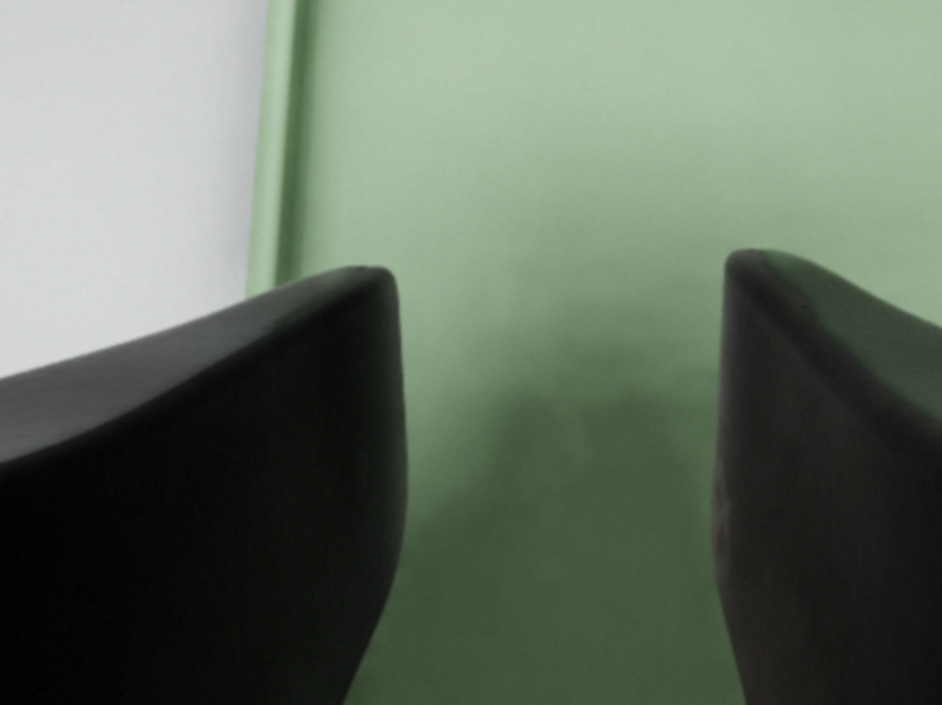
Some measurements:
the spot at pixel (560,395) distance along gripper axis: 8.3 centimeters
camera depth of the spot at pixel (7,30): 16.5 centimeters
sideways and up-down end effector shift to the spot at pixel (7,30): Left: 8.7 centimeters; up: 1.7 centimeters
